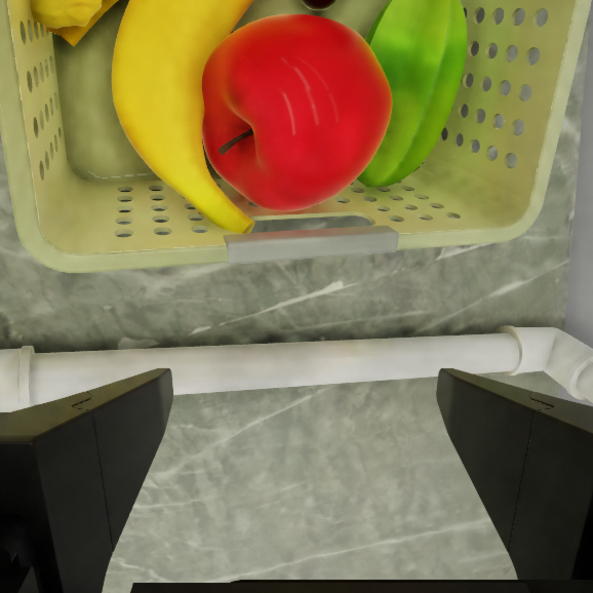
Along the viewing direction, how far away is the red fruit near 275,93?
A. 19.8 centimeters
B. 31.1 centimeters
A.
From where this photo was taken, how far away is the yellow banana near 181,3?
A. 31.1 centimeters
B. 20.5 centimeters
B.
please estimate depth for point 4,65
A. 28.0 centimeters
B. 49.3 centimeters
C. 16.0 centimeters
C.
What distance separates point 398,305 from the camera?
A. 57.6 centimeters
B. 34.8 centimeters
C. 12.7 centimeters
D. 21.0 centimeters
B.
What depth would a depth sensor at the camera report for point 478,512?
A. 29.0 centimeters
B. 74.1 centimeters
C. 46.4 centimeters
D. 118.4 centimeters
C.
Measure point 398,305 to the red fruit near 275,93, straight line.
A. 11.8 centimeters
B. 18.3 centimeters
B.
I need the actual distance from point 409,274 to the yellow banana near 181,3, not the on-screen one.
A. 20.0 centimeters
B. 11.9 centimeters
A.
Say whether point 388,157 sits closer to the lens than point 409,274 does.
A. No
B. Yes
B.
